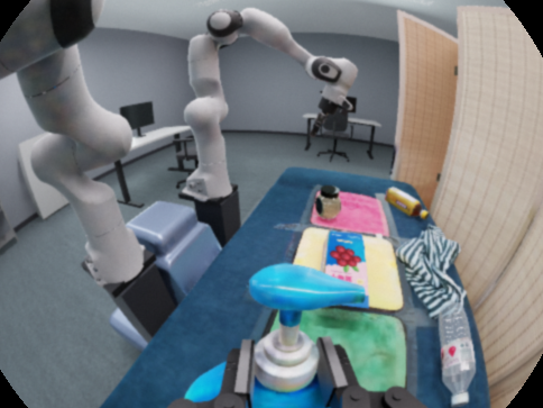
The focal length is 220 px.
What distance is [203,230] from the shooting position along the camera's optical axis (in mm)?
763

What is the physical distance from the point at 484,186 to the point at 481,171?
0.061m

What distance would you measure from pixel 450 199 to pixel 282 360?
3.497 ft

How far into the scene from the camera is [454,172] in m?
0.712

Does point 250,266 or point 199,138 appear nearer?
point 250,266

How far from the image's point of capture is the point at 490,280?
0.551 m

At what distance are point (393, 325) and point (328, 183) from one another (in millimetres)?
738

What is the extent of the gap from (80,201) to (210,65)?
582 millimetres

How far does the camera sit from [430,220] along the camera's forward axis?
70.9cm

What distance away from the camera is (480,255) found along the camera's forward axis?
613 millimetres

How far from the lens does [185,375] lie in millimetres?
273

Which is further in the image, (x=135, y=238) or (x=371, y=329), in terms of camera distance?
(x=135, y=238)

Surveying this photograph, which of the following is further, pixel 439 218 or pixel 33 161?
pixel 439 218

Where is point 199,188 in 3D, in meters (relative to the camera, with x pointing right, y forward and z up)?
(-0.291, 0.832, 0.063)

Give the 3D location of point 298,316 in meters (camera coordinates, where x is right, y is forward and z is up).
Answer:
(0.013, 0.089, -0.051)

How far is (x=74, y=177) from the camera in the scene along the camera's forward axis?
30.7 centimetres

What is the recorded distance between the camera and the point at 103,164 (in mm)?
349
